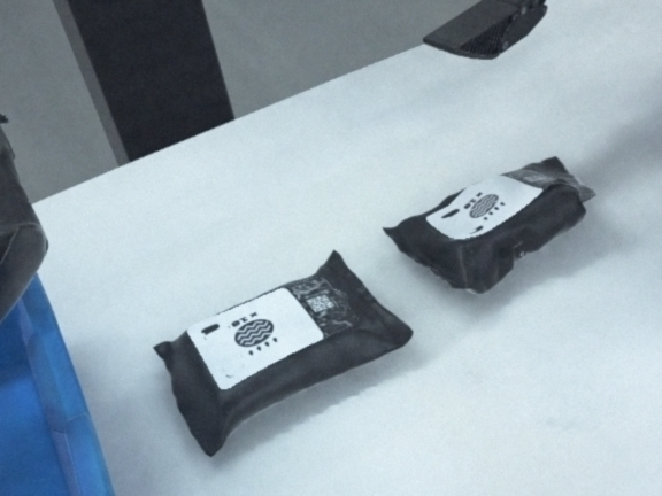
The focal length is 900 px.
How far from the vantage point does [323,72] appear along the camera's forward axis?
2261 mm

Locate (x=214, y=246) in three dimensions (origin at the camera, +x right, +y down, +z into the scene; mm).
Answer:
(-82, -1, 633)

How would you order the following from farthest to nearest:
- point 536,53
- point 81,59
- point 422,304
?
point 81,59, point 536,53, point 422,304

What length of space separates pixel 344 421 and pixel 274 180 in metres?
0.237

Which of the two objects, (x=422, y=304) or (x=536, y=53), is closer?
(x=422, y=304)

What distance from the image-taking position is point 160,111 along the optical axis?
111.0 centimetres

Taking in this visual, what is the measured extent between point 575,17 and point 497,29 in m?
0.277

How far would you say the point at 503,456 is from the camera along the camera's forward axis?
46.8cm

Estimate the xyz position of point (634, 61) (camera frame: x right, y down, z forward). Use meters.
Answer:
(0.247, -0.151, 0.724)

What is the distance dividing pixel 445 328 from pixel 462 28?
18.3 centimetres

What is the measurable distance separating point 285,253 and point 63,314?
15.4 centimetres

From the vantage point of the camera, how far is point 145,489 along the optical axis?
1.603 ft

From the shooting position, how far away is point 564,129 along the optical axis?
0.671 meters

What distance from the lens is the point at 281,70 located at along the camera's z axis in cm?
230.3

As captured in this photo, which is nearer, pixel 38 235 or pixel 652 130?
pixel 38 235

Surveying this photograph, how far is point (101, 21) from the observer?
101.3cm

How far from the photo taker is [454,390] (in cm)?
50.5
